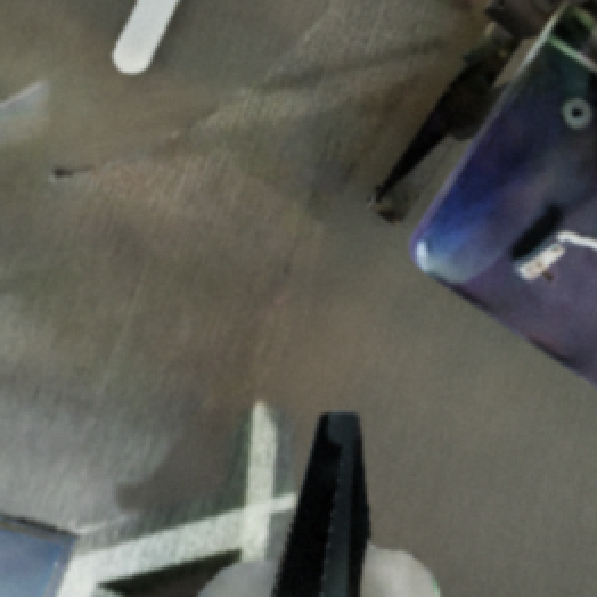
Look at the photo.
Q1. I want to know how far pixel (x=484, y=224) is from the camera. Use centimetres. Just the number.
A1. 28.1

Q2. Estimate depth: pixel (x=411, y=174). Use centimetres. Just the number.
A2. 100.5

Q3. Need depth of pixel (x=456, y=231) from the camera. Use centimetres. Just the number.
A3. 28.2

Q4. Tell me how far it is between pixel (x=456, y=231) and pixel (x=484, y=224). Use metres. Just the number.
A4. 0.018

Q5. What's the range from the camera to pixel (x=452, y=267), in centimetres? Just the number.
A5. 28.8

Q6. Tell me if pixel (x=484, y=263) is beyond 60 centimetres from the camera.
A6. Nope.

